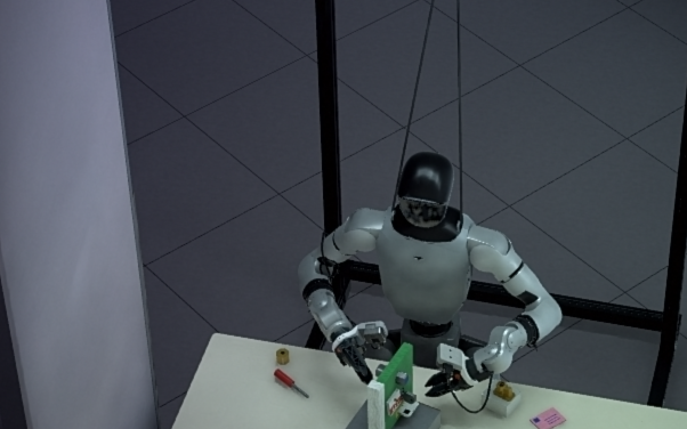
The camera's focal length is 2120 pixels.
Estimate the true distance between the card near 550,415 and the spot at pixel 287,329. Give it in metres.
Roughly 1.43m
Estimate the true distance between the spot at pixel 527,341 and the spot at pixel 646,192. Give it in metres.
Roughly 1.83m
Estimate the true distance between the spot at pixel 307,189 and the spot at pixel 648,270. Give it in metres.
Roughly 1.04m
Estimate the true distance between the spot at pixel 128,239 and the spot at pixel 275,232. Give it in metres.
Roughly 1.88m
